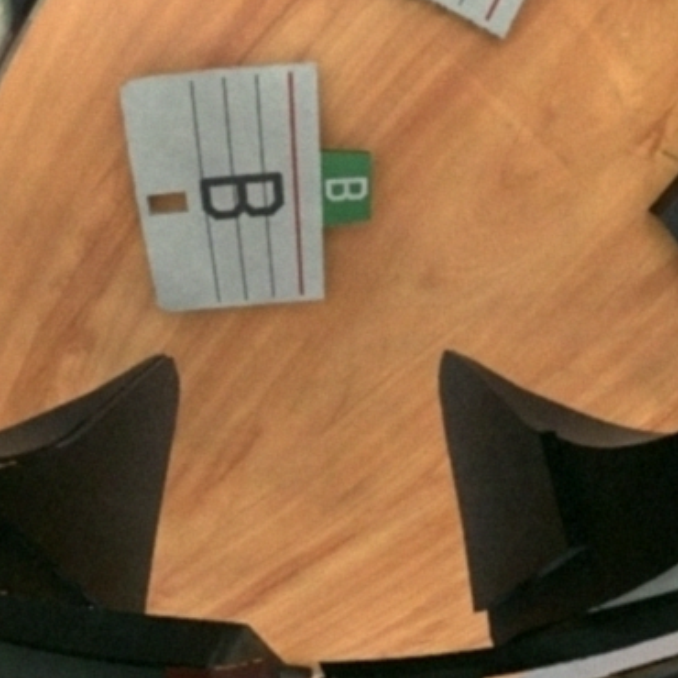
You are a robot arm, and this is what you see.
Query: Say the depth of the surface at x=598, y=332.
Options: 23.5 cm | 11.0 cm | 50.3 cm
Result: 23.5 cm
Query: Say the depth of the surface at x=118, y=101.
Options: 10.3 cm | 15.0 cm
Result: 15.0 cm
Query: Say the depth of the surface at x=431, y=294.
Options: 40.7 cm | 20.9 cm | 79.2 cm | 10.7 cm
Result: 20.9 cm
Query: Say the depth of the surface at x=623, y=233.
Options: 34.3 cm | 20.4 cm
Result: 20.4 cm
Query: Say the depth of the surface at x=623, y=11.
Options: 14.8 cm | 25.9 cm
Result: 14.8 cm
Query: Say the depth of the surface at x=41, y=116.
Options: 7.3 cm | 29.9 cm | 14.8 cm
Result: 14.8 cm
